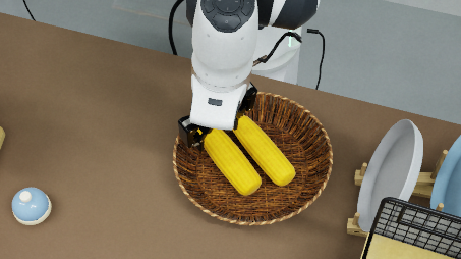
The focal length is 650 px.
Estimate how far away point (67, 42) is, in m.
1.335
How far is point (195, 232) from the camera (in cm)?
110.6
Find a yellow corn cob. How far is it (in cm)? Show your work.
Position in the image: (242, 174)
Edges: (220, 171), (243, 153)
Apparent size = sqrt((243 - 220)^2 + (171 - 153)^2) = 29 px
Real size: about 4.9 cm
Distance = focal length * real size / apparent size = 650 * 4.9 / 29 = 109.8 cm
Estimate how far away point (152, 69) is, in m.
1.288
